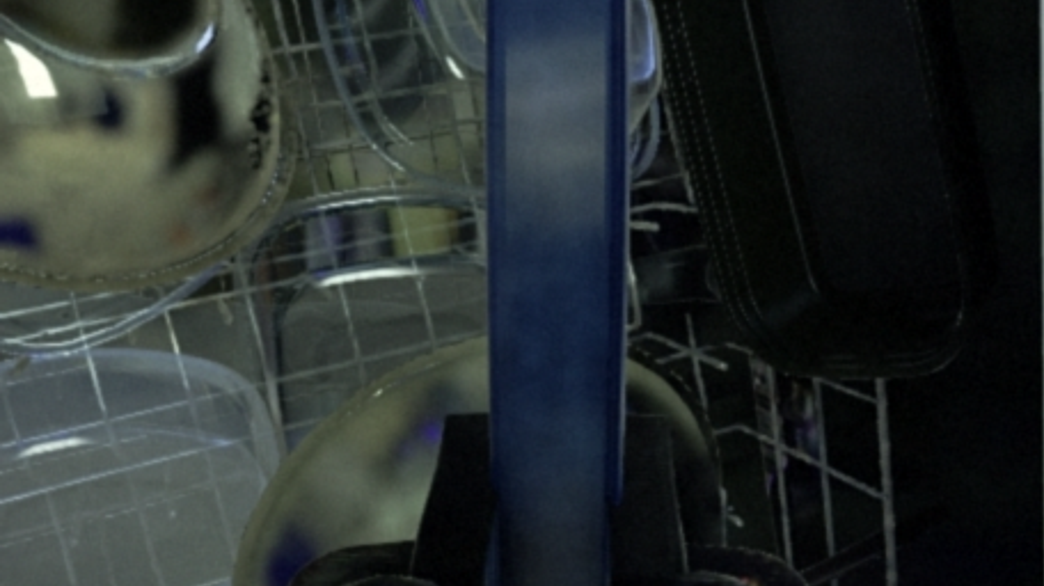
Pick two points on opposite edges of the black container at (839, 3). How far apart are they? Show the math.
Actual size: about 14.2 cm
Opposite edges: (680, 138), (965, 78)
Size in the image = sqrt((965 - 680)^2 + (138 - 78)^2) = 291 px
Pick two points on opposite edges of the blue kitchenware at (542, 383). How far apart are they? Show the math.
Actual size: about 1.4 cm
Opposite edges: (488, 383), (625, 383)
Size in the image = 625 - 488 = 137 px
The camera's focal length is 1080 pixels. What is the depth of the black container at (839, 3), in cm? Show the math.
Depth = focal length * actual size / size in the image = 1080 * 14.2 / 291 = 52.7 cm
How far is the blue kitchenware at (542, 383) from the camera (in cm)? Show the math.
Depth = focal length * actual size / size in the image = 1080 * 1.4 / 137 = 11.0 cm
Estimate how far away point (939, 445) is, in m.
1.110
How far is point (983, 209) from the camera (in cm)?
46.6
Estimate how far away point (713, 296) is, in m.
0.648
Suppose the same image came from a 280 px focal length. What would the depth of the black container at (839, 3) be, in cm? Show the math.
Depth = focal length * actual size / size in the image = 280 * 14.2 / 291 = 13.7 cm
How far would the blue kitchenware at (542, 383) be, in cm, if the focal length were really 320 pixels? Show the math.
Depth = focal length * actual size / size in the image = 320 * 1.4 / 137 = 3.3 cm
